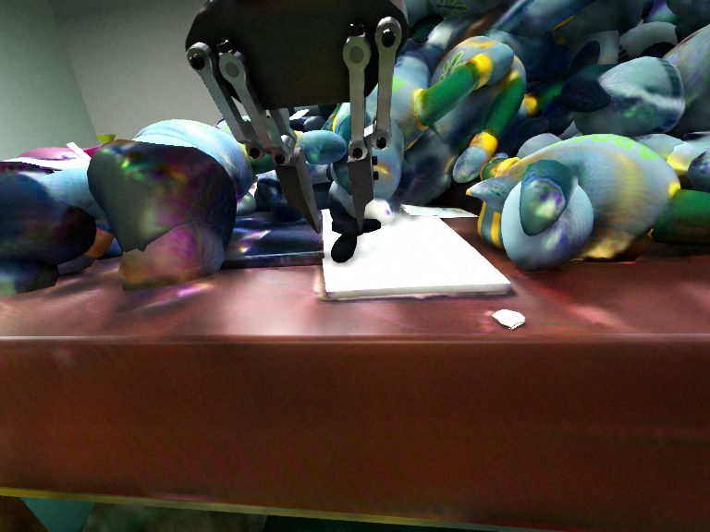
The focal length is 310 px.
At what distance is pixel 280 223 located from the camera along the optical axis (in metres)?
0.309

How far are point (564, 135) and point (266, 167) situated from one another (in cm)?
28.2

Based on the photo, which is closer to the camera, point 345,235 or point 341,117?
point 345,235

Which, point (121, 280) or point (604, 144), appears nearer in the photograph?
point (121, 280)

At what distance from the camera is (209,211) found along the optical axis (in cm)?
12.1

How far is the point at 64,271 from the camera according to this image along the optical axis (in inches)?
8.75

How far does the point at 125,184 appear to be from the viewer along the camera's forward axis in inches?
4.14

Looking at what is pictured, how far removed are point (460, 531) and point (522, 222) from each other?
70.9 cm

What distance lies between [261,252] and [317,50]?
0.448 ft

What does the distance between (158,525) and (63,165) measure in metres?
0.580

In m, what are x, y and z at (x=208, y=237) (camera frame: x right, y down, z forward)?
(-0.056, -0.011, 0.119)

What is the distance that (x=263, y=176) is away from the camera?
302mm

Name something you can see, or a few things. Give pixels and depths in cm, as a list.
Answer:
- white rectangular slab [433,264]: 18.6 cm

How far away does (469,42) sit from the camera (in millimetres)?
286

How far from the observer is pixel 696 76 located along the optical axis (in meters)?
0.205

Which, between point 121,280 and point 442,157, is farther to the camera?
point 442,157

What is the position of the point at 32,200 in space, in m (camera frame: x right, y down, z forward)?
(-0.132, -0.027, 0.127)

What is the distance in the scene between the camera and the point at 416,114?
26.2 centimetres
